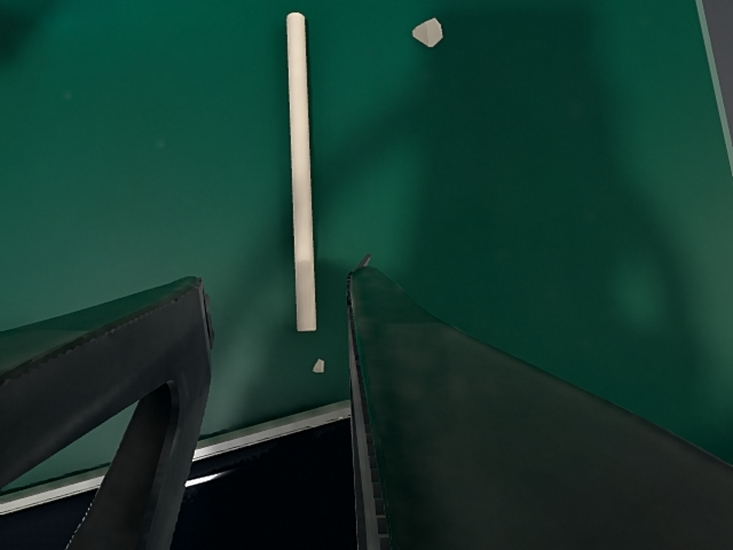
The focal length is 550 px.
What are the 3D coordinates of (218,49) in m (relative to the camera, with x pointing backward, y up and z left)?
(-0.143, 0.058, 0.038)

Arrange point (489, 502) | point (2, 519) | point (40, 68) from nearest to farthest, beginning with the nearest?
point (489, 502) → point (2, 519) → point (40, 68)

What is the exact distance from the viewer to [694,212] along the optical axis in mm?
143

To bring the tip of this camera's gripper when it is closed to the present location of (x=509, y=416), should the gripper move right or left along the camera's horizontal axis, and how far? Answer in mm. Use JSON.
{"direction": "right", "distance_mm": 22}

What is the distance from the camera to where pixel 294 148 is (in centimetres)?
13.7

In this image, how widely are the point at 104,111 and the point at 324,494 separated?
108mm

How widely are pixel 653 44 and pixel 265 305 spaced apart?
0.123 meters

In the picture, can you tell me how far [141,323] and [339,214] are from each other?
3.29 inches

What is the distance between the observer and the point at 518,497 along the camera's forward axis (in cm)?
2.3

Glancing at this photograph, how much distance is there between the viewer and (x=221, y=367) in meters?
0.136

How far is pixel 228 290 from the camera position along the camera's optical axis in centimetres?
13.7

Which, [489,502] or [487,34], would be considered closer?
[489,502]

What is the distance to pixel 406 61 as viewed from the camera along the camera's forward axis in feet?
0.474

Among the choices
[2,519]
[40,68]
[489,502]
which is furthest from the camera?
[40,68]

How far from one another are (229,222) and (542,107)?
86 mm

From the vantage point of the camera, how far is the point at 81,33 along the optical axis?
0.143 m

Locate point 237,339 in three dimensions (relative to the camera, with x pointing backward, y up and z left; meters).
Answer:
(-0.136, -0.016, 0.032)

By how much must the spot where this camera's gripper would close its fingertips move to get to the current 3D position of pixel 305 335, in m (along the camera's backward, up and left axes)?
(-0.047, -0.010, 0.001)

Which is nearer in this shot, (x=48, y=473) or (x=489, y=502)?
(x=489, y=502)

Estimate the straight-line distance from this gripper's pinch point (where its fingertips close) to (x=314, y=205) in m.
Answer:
0.055

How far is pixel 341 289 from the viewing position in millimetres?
138

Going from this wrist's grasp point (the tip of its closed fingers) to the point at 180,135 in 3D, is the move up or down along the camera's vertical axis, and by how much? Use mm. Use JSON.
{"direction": "up", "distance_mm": 40}

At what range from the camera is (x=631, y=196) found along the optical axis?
142 mm

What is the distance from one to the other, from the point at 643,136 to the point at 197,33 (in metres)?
0.119

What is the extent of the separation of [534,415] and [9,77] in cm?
16.0

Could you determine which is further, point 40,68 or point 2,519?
point 40,68

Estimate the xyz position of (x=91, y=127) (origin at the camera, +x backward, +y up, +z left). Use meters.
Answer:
(-0.140, 0.037, 0.070)
